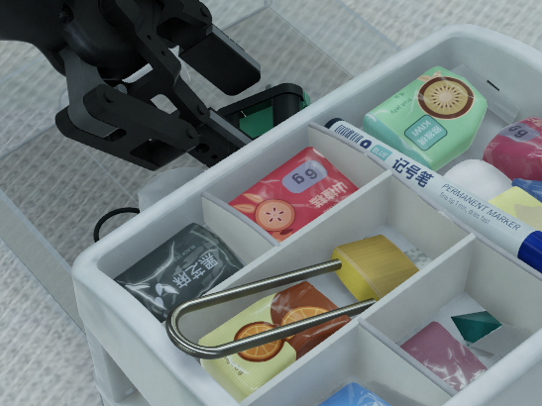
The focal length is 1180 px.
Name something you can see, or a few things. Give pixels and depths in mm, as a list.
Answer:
- yellow brass padlock (358, 272): 453 mm
- green candy packet (453, 121): 504 mm

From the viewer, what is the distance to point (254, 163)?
0.49 meters

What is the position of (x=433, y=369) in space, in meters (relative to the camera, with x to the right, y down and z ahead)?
(0.060, 0.062, 0.435)

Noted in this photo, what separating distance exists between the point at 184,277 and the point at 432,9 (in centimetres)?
44.9

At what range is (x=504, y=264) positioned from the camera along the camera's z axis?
0.43 metres

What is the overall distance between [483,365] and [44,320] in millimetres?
325

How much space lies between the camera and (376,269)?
0.46 m

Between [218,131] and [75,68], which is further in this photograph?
[218,131]

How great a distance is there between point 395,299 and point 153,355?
90mm

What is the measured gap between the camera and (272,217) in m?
0.48

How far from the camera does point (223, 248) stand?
46.7cm

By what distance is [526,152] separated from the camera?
1.563 feet

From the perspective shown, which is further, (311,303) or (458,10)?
(458,10)

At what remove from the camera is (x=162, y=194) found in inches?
21.24

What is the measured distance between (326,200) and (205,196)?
50 millimetres

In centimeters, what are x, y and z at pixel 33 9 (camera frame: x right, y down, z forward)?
(-9.2, -7.5, 45.8)

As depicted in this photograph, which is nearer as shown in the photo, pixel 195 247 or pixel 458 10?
pixel 195 247

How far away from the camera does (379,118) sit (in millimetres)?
510
